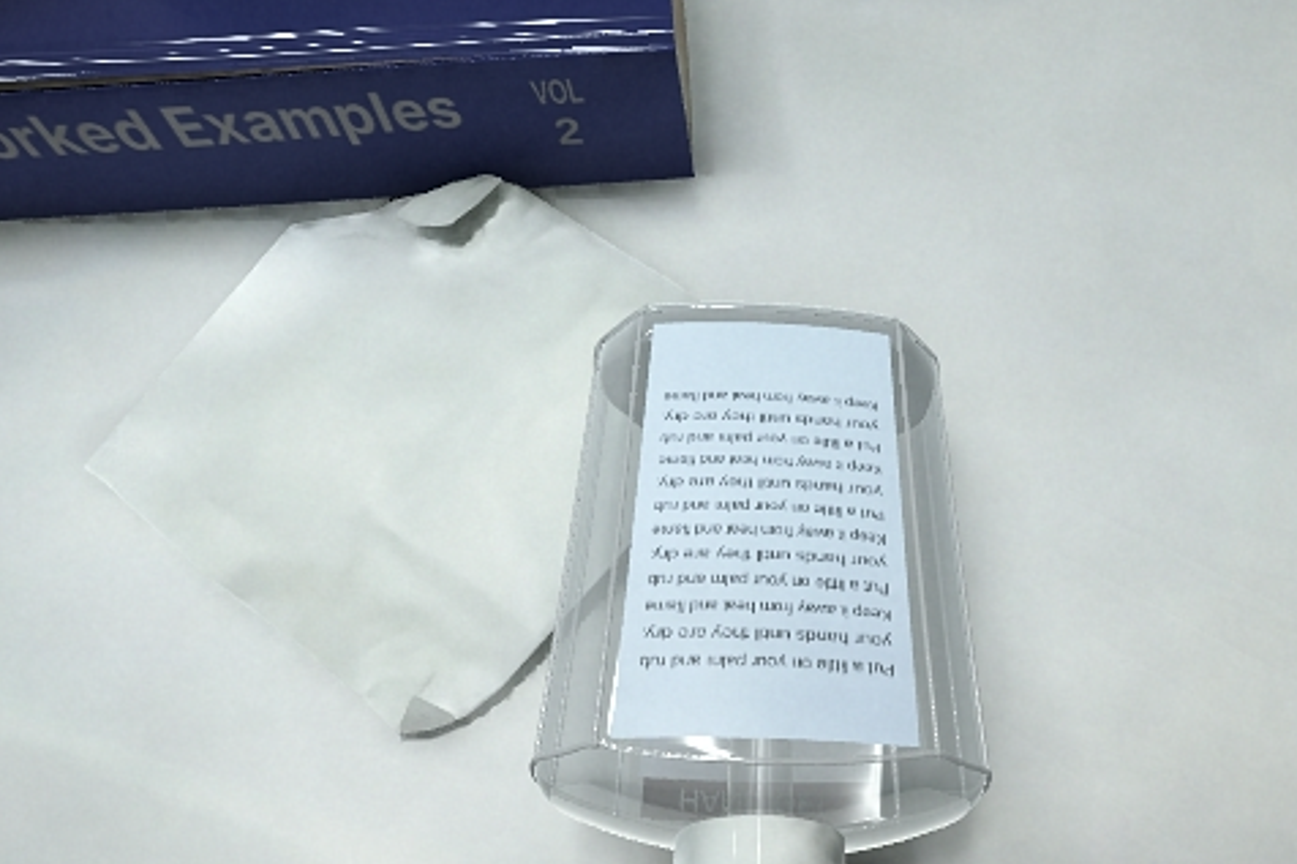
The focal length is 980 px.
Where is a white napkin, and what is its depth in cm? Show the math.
Position in the image: (301, 410)
Opposite edges: (259, 615), (588, 232)
Apparent span = sqrt((588 - 259)**2 + (615 - 232)**2) = 505 px
Actual span ~ 12.3 cm
Distance from the camera = focal length * actual span / apparent span = 980 * 12.3 / 505 = 23.9 cm
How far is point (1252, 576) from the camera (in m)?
0.213
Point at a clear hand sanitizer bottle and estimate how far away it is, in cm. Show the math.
Position in the image: (835, 606)
Opposite edges: (545, 685), (988, 755)
Apparent span = sqrt((988 - 545)**2 + (755 - 685)**2) = 448 px
Actual span ~ 7.3 cm
Distance from the camera = focal length * actual span / apparent span = 980 * 7.3 / 448 = 16.0 cm
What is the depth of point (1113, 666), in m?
0.203
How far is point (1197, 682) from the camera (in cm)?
20.2
